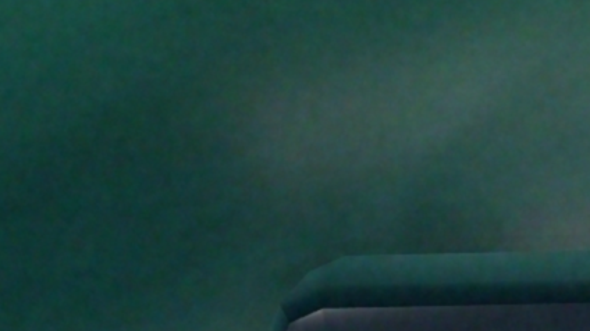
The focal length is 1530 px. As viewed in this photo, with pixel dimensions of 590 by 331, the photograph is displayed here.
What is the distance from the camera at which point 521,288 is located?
10.2cm

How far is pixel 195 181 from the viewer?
5.66 inches

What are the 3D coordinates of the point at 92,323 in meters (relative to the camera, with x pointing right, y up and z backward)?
(-0.019, -0.015, -0.145)

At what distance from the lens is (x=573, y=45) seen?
14.1 cm

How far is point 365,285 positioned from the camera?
10.3 cm

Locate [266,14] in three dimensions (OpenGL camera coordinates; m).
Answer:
(-0.003, 0.014, -0.143)

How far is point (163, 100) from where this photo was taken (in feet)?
0.472

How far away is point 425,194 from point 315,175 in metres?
0.010

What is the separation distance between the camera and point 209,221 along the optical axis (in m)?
0.144

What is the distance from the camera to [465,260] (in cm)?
12.2

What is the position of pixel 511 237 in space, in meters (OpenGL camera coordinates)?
(0.020, -0.007, -0.141)

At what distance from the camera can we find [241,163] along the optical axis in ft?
0.471

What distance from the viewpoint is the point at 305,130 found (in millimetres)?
143
